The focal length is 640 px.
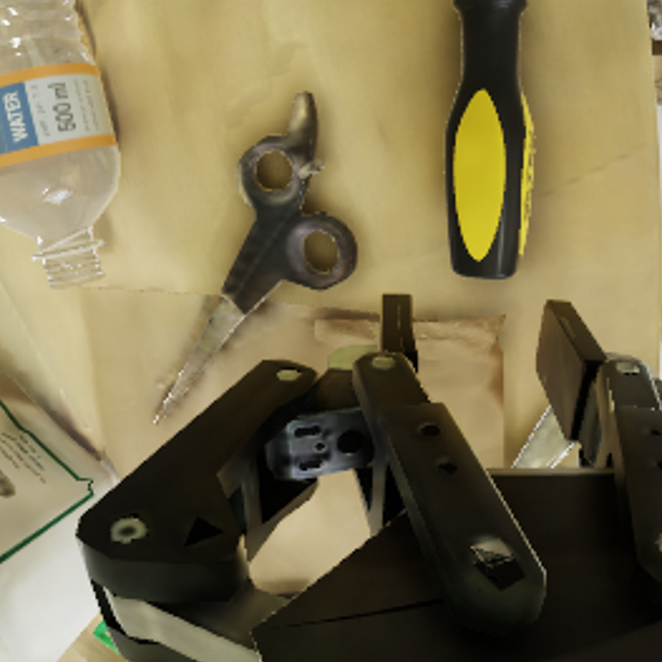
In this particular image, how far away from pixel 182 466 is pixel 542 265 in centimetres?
15.6

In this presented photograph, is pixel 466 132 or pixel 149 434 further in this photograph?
pixel 149 434

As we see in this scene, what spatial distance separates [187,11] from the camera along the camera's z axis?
0.764 ft

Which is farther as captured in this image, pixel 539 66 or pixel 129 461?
pixel 129 461

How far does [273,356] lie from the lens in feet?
0.87

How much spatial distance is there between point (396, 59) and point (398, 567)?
17.9 centimetres

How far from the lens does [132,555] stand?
0.08 meters

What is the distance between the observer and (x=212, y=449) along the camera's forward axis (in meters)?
0.10

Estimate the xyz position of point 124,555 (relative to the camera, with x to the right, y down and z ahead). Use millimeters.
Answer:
(-27, 29, 76)

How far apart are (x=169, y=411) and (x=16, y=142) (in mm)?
146

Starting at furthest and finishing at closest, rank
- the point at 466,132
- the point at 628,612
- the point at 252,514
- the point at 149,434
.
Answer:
the point at 149,434, the point at 466,132, the point at 252,514, the point at 628,612

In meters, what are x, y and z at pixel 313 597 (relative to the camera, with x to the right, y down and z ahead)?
(-0.002, 0.034, 0.076)

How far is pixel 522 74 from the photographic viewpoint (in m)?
0.19

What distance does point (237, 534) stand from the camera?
81 millimetres

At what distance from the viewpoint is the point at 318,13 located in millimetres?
212

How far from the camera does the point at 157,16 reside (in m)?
0.24

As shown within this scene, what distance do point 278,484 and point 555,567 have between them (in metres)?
0.06

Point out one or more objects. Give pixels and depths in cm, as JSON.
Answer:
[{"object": "scissors", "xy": [263, 273], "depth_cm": 24.8}, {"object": "clear plastic bottle", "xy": [46, 142], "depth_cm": 22.2}]
